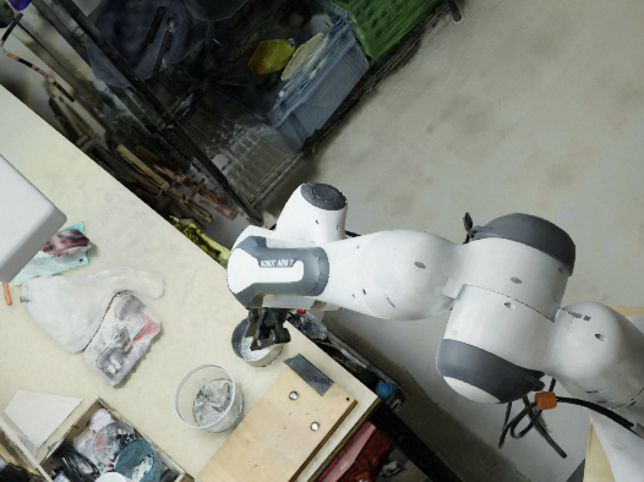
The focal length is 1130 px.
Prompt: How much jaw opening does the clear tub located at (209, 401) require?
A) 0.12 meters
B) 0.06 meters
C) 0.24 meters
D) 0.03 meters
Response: A)

